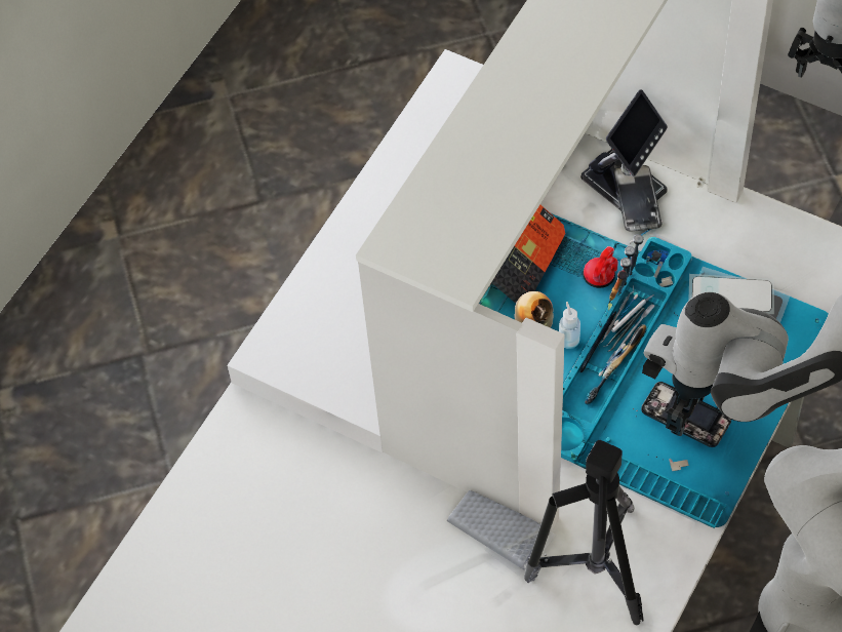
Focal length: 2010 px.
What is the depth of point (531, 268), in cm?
363.7
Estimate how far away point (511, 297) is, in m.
3.605
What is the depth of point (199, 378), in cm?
447.9
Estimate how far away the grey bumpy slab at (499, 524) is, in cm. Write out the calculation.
True span ≈ 7.5 cm
Opposite edges: (485, 545), (511, 509)
Apparent span = √((511 - 485)² + (545 - 509)²) = 44 px
Distance from the camera = focal length × true span / apparent span = 2010 × 7.5 / 44 = 342.6 cm
